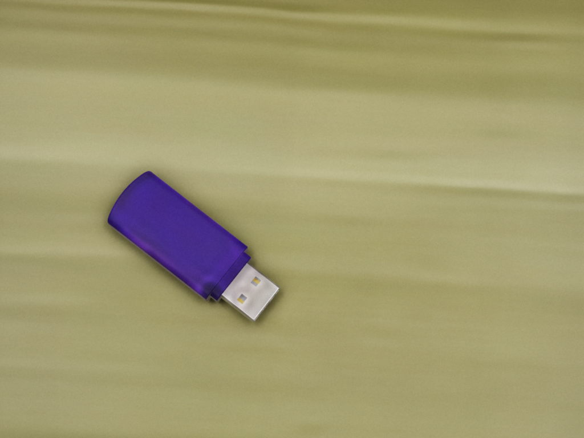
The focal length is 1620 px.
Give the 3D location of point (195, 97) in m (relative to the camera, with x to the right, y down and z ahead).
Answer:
(-0.027, -0.034, 0.459)

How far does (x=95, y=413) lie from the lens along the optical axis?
17.42 inches

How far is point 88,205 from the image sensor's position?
45.3 cm

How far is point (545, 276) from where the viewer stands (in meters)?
0.451

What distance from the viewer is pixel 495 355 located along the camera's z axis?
0.446 meters

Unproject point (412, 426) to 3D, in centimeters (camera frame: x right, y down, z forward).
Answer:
(3.3, 5.7, 44.2)

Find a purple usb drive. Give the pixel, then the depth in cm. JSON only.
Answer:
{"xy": [217, 254], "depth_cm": 44.3}

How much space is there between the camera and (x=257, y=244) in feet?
1.481

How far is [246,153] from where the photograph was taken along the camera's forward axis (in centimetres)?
45.6

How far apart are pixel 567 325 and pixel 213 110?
4.57 inches

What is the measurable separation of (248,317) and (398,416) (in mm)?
49

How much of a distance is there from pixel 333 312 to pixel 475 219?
48 mm

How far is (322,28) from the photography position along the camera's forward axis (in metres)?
0.463

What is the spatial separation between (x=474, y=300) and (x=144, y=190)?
0.096m

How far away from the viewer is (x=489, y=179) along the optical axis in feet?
1.495
